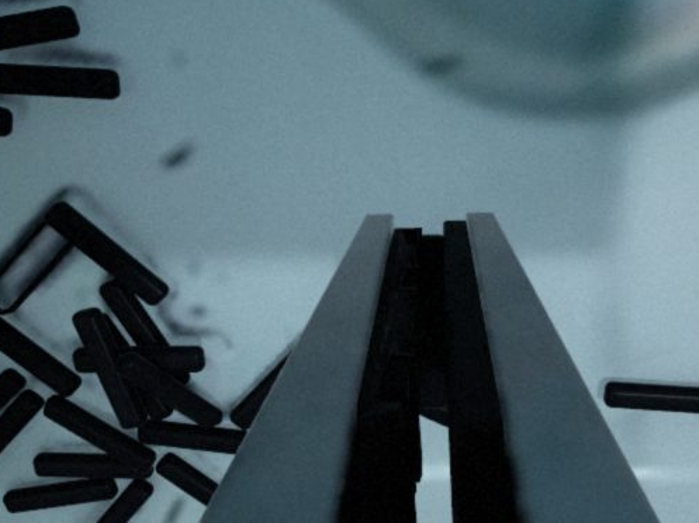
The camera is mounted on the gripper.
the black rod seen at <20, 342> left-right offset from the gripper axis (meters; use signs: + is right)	-0.083
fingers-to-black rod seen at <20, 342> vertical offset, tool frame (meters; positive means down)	0.026
